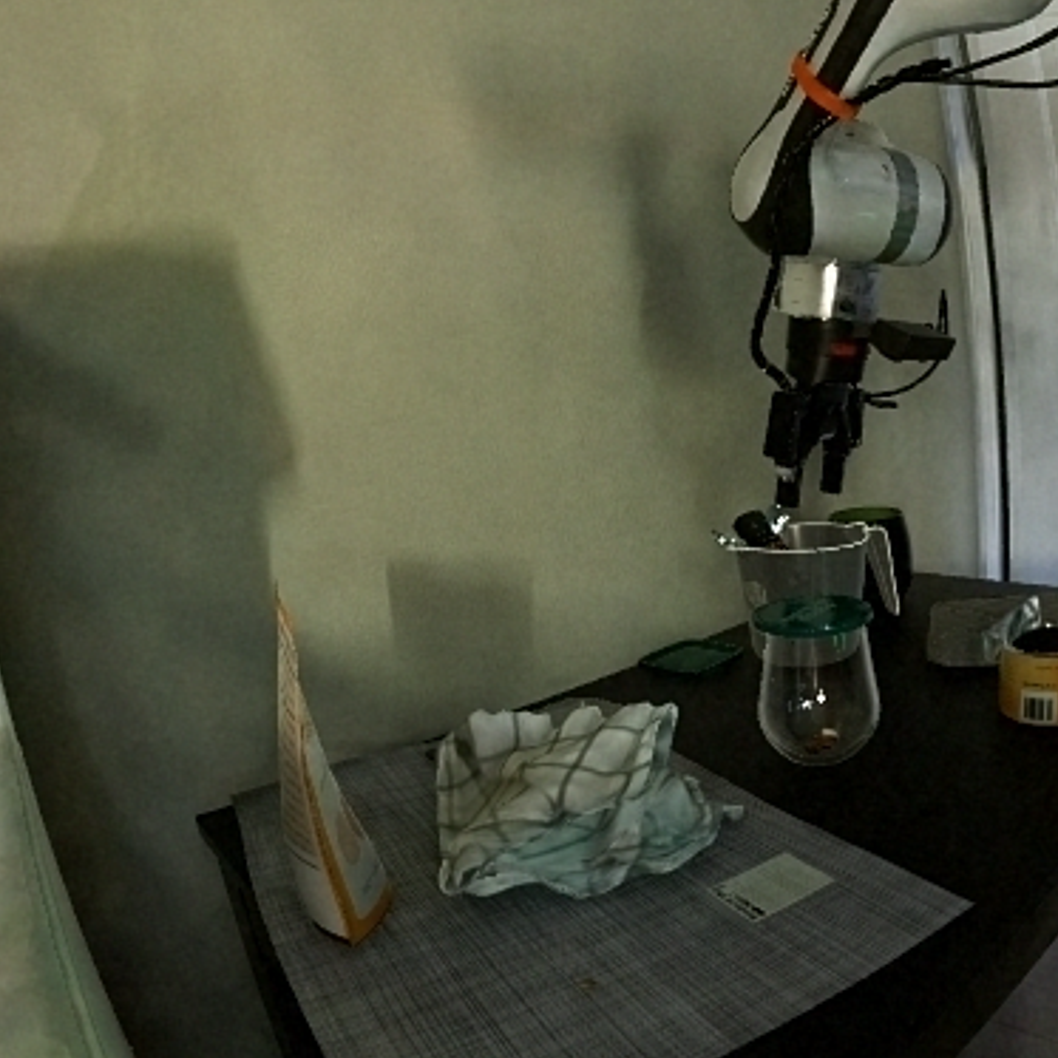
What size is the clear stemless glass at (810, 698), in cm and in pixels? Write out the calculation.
Physical size ≈ 8.5 cm
Edge pixels: (760, 701), (879, 694)
Size in pixels = √((879 − 760)² + (701 − 694)²) = 119 px
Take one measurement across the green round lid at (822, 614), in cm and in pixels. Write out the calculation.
Physical size ≈ 8.7 cm
Edge pixels: (752, 621), (873, 610)
Size in pixels = √((873 − 752)² + (621 − 610)²) = 121 px
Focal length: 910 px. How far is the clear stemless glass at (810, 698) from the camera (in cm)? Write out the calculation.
Distance from the camera = focal length × physical size / size in pixels = 910 × 8.5 / 119 = 65.0 cm
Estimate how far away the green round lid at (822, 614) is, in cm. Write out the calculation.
Distance from the camera = focal length × physical size / size in pixels = 910 × 8.7 / 121 = 65.4 cm
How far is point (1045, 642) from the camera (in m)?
0.701
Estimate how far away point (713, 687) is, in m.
0.820
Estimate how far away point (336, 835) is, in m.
0.447
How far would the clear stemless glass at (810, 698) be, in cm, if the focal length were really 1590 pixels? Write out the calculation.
Distance from the camera = focal length × physical size / size in pixels = 1590 × 8.5 / 119 = 113.6 cm
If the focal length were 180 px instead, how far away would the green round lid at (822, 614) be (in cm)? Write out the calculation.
Distance from the camera = focal length × physical size / size in pixels = 180 × 8.7 / 121 = 12.9 cm
